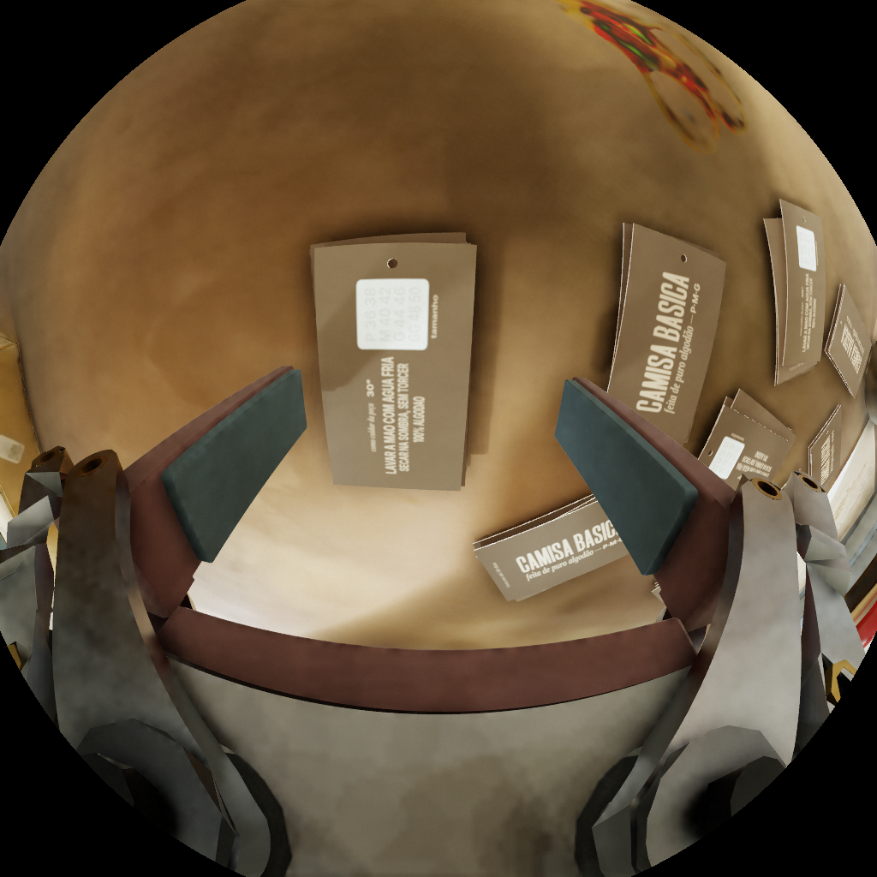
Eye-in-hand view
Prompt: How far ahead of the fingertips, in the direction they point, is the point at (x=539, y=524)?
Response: About 0.9 centimetres.

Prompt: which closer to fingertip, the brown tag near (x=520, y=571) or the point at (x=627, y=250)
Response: The point at (x=627, y=250).

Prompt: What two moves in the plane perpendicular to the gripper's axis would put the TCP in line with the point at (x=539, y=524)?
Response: Right 5.0 centimetres and down 7.0 centimetres.

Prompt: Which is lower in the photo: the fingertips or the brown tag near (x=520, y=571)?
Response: The brown tag near (x=520, y=571).

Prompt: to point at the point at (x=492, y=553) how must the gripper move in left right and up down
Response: Right 2.8 centimetres and down 8.5 centimetres.

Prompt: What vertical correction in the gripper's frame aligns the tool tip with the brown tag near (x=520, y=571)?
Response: Down 9.9 centimetres.

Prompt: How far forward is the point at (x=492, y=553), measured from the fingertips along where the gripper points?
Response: About 0.6 centimetres.

